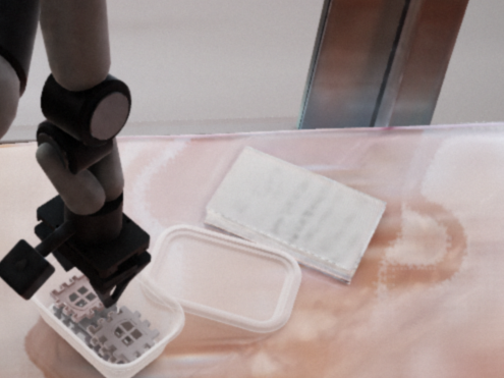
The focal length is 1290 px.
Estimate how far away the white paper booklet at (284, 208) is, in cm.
146.0
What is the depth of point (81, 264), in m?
1.257
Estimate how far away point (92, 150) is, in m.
1.178
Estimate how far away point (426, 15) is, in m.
1.606
